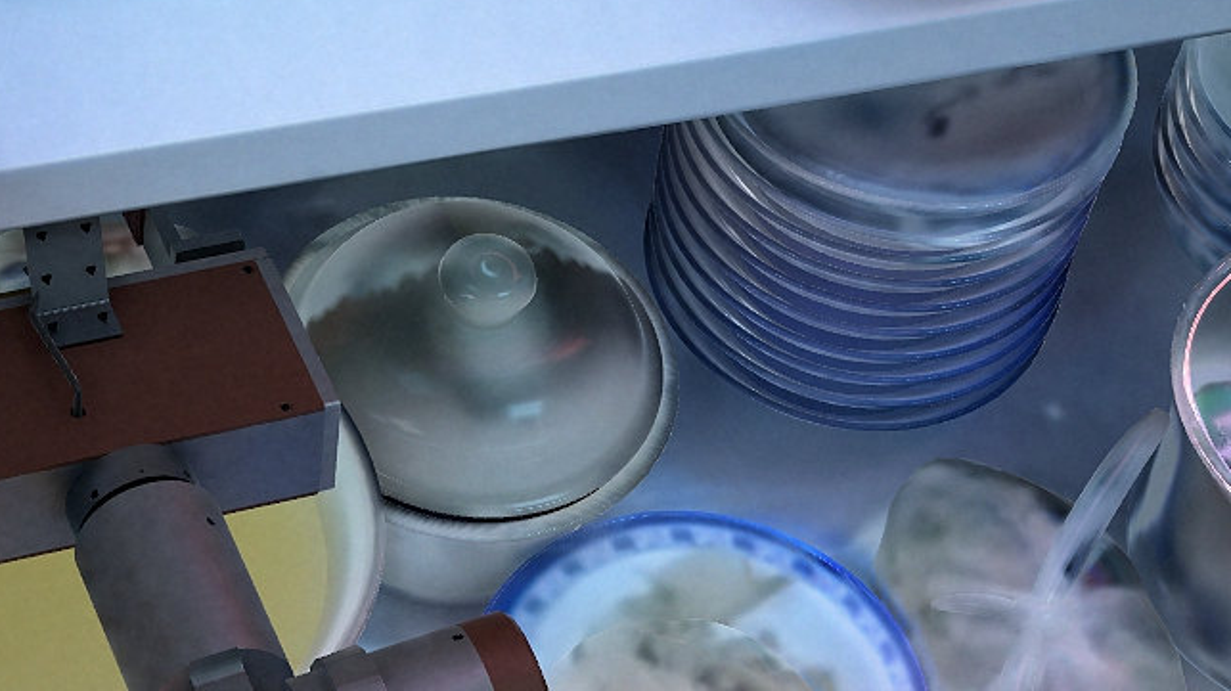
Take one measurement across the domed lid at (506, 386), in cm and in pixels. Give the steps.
True size ≈ 13.4 cm
Endpoints: (421, 205), (562, 505)
Size in pixels = √((562 - 421)² + (505 - 205)²) = 331 px
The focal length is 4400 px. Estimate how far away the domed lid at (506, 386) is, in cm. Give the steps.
Depth = focal length · true size / size in pixels = 4400 · 13.4 / 331 = 178.1 cm
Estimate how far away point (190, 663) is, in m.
1.42
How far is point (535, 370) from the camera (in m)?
1.66
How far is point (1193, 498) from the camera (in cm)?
171.6
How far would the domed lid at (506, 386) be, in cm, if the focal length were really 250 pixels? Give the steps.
Depth = focal length · true size / size in pixels = 250 · 13.4 / 331 = 10.1 cm
